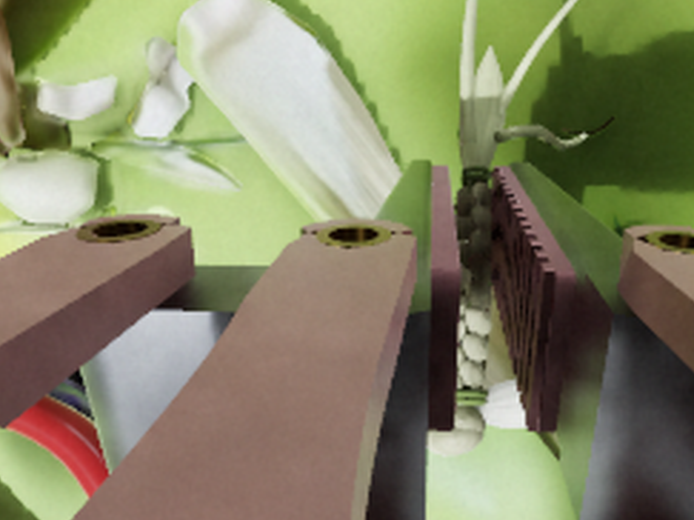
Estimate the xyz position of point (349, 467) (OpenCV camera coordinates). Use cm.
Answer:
(0.0, 0.7, 2.0)

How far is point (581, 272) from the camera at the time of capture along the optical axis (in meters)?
0.052

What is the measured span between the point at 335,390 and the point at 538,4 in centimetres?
20.2

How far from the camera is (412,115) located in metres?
0.190

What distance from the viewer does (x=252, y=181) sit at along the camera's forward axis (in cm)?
19.4

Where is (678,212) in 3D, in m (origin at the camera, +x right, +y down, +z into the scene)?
(0.108, -0.015, 0.167)

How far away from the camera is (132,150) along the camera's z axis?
199 millimetres

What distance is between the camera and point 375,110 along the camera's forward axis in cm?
19.3

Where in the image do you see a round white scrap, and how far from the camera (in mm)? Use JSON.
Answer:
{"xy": [52, 192], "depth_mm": 193}

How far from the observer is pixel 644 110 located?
6.95 inches

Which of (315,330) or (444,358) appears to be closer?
(315,330)

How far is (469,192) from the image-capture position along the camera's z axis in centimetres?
10.7

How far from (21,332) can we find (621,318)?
0.125 feet

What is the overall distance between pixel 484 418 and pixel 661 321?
0.217ft

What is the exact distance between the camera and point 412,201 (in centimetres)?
7.7

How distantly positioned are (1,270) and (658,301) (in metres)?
0.043
